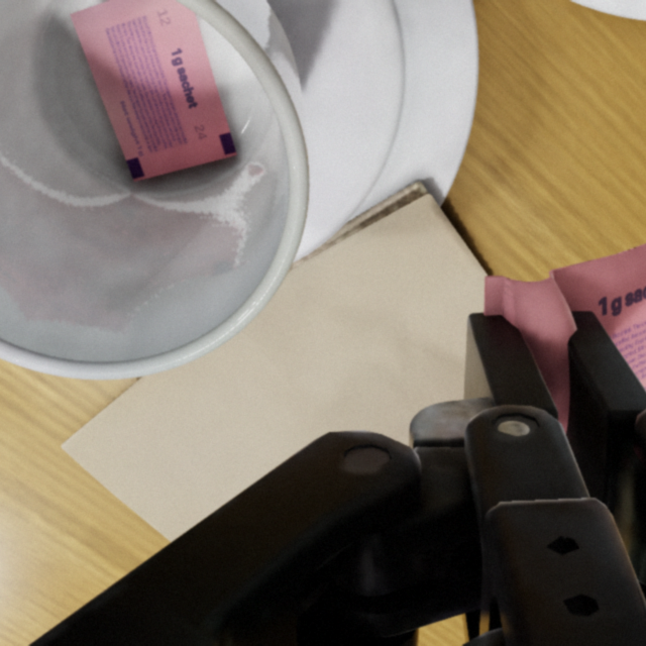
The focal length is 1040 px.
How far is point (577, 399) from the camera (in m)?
0.150
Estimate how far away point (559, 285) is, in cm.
16.6
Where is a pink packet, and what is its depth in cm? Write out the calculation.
Pixel: (141, 44)
Edges: (102, 99), (210, 66)
Size in the image = sqrt((210 - 102)^2 + (99 - 66)^2) = 113 px
Physical size ≈ 3.4 cm
Depth = focal length * physical size / size in the image = 1040 * 3.4 / 113 = 31.3 cm
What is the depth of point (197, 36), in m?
0.308
